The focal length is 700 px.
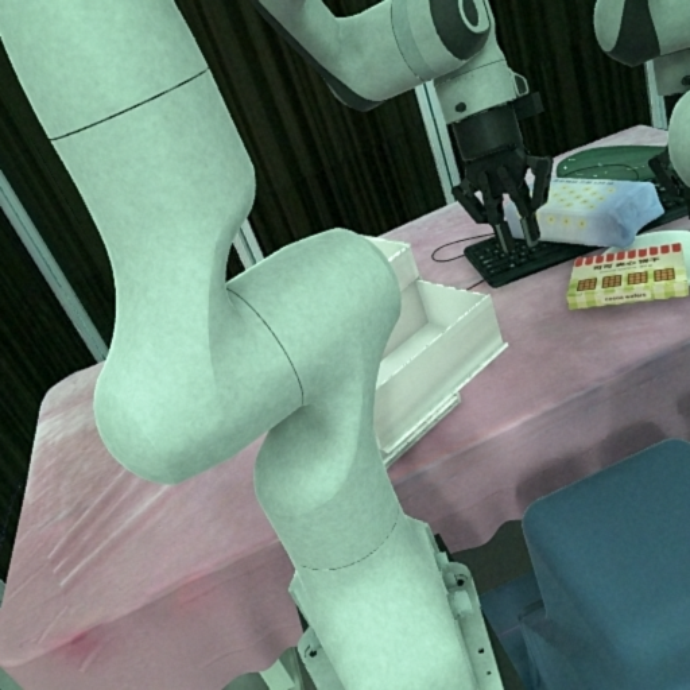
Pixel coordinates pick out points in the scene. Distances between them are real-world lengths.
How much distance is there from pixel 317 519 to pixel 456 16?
51.6 centimetres

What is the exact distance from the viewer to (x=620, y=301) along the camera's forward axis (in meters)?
0.990

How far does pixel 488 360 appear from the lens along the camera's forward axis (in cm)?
78.6

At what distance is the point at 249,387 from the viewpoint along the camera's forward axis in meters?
0.478

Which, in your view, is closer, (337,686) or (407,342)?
(337,686)

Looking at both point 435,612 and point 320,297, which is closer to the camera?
point 320,297

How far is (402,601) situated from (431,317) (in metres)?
0.389

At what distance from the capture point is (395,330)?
2.829ft

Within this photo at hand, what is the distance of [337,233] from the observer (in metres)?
0.545

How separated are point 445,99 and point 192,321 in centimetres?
52.0

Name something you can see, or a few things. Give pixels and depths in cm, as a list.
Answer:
- black keyboard (539, 260): 118.4 cm

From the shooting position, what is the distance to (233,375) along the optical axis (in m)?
0.470

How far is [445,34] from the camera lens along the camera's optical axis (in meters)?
0.717

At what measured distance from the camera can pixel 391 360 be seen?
2.799 ft

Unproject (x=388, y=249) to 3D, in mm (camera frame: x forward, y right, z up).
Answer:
(877, 55, 119)

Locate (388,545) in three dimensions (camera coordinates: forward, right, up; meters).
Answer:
(0.599, 0.037, -0.171)

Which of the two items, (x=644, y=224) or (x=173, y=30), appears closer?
(x=173, y=30)

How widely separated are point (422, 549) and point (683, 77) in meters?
0.627
